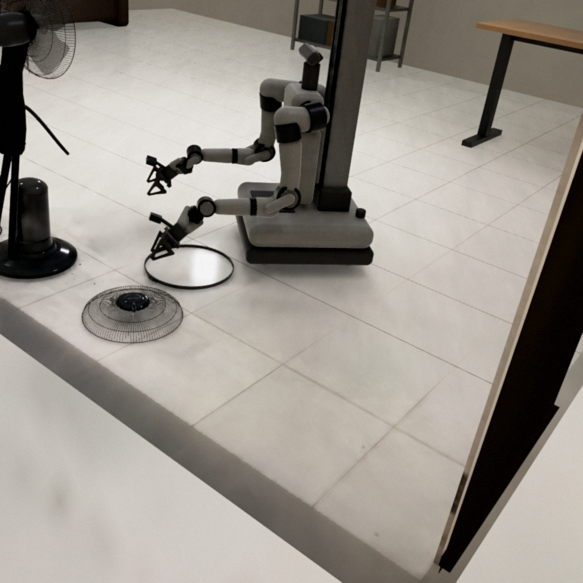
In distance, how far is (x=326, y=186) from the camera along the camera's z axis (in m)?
2.48

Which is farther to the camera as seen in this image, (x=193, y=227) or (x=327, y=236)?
(x=327, y=236)

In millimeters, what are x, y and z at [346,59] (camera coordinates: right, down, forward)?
(190, -803, 2244)

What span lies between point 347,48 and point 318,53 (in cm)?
9.9

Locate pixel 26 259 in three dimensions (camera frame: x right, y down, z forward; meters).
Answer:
(-0.919, -0.112, 2.249)

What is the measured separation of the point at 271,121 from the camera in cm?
254.0

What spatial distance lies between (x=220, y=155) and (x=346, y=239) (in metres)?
0.64

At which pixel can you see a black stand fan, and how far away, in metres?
(32, 38), 1.971 metres

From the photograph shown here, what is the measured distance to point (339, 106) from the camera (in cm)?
232.5

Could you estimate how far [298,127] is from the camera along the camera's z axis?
7.106ft

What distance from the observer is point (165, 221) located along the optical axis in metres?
2.20

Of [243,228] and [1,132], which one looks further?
[243,228]

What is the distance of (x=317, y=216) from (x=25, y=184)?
1.03m

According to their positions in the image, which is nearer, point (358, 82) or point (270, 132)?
point (358, 82)

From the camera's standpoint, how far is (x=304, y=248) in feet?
7.88

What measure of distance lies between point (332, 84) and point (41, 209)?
43.28 inches

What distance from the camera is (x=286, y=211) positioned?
245.0 cm

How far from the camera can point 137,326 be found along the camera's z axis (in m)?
1.99

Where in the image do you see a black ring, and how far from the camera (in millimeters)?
(187,287), 2266 millimeters
